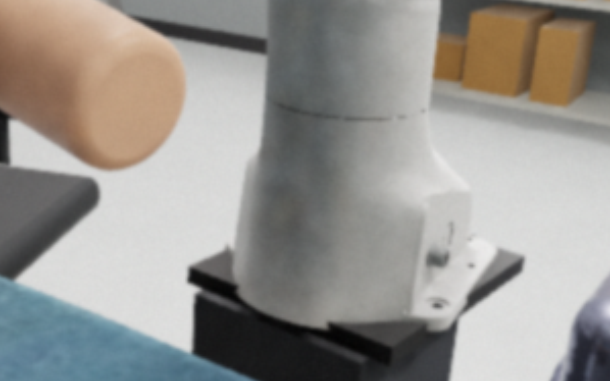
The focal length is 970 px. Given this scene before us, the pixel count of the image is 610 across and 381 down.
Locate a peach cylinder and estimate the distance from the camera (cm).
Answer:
(68, 35), 23.3 cm

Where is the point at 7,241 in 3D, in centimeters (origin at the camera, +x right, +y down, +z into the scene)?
(-43.4, 7.5, 138.0)

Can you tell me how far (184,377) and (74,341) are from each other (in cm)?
8.2

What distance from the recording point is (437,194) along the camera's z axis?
665 millimetres

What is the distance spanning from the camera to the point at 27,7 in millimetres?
245

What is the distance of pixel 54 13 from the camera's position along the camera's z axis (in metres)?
0.241

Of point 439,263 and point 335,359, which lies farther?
point 439,263

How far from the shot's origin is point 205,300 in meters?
0.689

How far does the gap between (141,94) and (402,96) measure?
0.393m

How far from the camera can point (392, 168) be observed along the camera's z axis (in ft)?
2.069

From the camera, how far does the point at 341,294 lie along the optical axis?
64.0 cm

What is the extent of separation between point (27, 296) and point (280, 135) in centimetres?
21.0

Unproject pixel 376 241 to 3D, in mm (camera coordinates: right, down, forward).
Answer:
(46, 33, 636)

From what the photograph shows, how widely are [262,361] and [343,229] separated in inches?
4.51

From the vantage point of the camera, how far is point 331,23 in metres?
0.592

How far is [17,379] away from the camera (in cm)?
55.9
